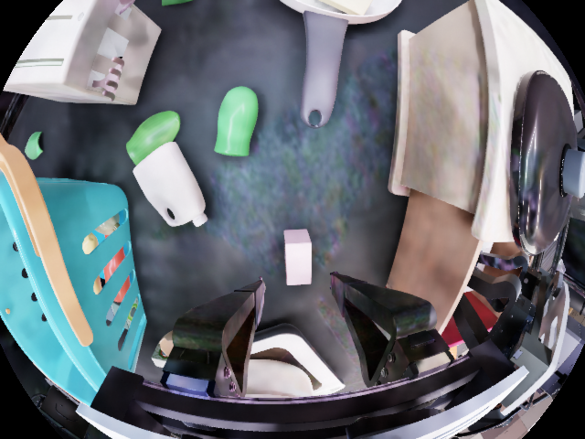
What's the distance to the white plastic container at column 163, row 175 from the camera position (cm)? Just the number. 13.6
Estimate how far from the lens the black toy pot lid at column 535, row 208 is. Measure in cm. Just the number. 5.7
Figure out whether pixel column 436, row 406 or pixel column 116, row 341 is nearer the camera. pixel column 436, row 406
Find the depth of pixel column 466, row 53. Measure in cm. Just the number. 7.2
